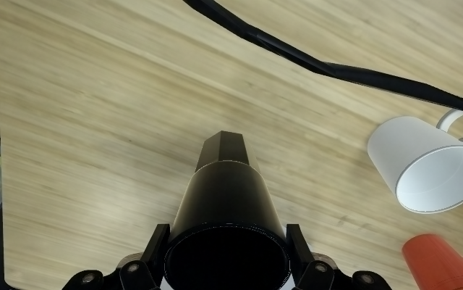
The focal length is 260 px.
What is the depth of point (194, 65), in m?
0.254
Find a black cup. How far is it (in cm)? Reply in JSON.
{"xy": [215, 219], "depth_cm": 13.4}
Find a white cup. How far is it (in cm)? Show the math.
Position in the image: (435, 181)
Edges: (415, 117), (415, 212)
Span in pixels = 212 − 117 = 95 px
Real span ≈ 9.3 cm
Distance = focal length × real span / span in pixels = 260 × 9.3 / 95 = 25.5 cm
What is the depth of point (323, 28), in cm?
23.5
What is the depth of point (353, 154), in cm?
30.1
